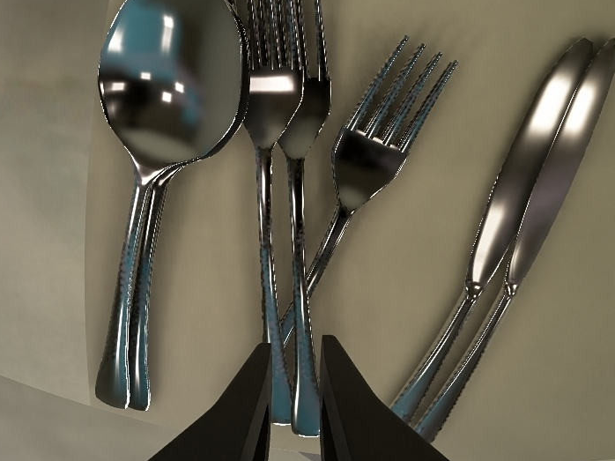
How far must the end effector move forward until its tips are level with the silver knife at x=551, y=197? 6cm
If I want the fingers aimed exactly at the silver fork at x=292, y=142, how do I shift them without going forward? left by 0cm, up by 4cm
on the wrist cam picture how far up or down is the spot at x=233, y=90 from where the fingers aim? up by 6cm
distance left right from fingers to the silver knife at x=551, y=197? right by 10cm
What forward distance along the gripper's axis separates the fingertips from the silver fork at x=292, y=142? 6cm
